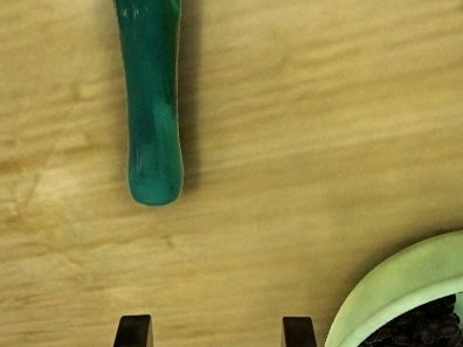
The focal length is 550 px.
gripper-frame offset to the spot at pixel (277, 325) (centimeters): 3 right, 9 down, 12 forward
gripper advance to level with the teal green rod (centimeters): 10
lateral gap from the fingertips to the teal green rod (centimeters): 3 left
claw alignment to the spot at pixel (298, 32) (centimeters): 3 right, 5 up
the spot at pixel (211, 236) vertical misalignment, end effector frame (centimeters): 4 down
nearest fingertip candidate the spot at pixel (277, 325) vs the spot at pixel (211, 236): spot at pixel (211, 236)
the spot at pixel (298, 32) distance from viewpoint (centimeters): 22
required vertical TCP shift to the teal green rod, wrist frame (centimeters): 5 up
